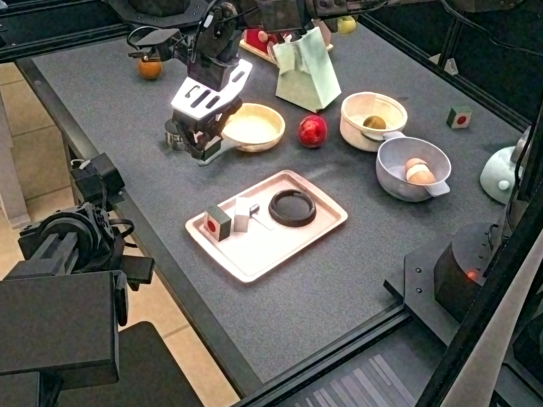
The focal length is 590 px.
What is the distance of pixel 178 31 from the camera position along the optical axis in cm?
74.3

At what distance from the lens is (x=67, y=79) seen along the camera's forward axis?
1109 millimetres

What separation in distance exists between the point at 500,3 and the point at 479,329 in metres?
0.31

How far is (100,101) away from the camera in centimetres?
106.8

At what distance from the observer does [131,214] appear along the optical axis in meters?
0.87

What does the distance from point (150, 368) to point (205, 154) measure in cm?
90.6

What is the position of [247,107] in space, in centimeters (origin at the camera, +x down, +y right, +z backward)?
(-17.3, -4.3, -105.4)

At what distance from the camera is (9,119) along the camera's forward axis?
2.21 m

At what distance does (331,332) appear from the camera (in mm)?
756

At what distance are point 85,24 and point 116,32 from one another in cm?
8.4

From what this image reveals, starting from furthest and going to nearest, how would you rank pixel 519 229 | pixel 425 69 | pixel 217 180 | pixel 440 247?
pixel 425 69 → pixel 217 180 → pixel 440 247 → pixel 519 229

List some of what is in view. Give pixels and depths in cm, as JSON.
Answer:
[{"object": "grey cookware", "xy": [397, 157], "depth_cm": 100.6}, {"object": "red round toy", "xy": [313, 135], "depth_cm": 99.8}, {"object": "cream pot", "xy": [351, 124], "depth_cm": 100.4}, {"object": "black round dish", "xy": [291, 203], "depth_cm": 90.9}, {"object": "white block", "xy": [244, 209], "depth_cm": 84.5}]

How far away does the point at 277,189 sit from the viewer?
937 millimetres

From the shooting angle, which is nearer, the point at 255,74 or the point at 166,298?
the point at 255,74

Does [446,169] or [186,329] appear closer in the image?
[446,169]

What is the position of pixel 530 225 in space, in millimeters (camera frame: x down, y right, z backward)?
(10, 121, -272)

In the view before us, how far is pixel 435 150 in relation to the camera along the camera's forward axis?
3.211 feet

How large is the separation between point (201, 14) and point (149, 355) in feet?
2.88
